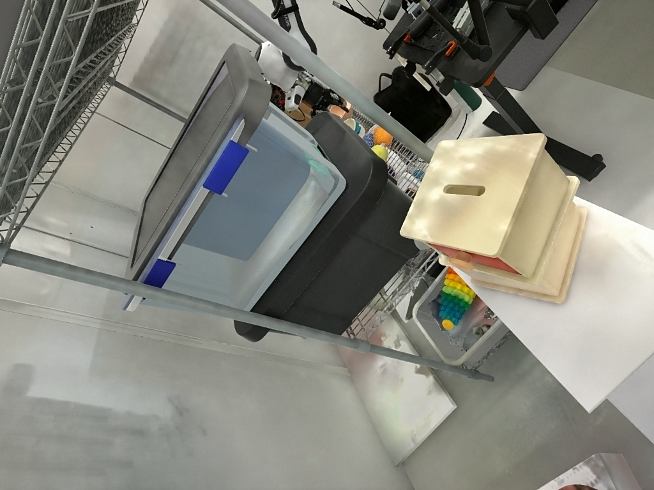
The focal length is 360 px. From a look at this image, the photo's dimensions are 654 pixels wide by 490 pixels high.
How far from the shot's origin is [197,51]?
1.69m

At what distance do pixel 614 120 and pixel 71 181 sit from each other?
2.42m

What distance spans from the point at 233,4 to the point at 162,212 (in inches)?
17.50

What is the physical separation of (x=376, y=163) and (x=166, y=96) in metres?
1.44

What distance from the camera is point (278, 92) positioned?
1644 millimetres

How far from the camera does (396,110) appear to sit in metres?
2.01

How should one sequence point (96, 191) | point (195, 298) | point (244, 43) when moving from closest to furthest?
point (195, 298), point (244, 43), point (96, 191)

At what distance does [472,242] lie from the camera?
452mm

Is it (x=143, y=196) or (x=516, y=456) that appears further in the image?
(x=143, y=196)

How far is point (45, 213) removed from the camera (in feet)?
5.11

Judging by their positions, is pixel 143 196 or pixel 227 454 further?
pixel 143 196

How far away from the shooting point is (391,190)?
31.56 inches

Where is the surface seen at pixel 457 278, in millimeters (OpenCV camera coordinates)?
(448, 115, 1234)

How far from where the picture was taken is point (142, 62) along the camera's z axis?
1640mm

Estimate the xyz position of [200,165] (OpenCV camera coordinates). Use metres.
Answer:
(-0.221, -0.139, 0.630)

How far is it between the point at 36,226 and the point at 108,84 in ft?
2.19

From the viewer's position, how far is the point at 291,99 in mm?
1158
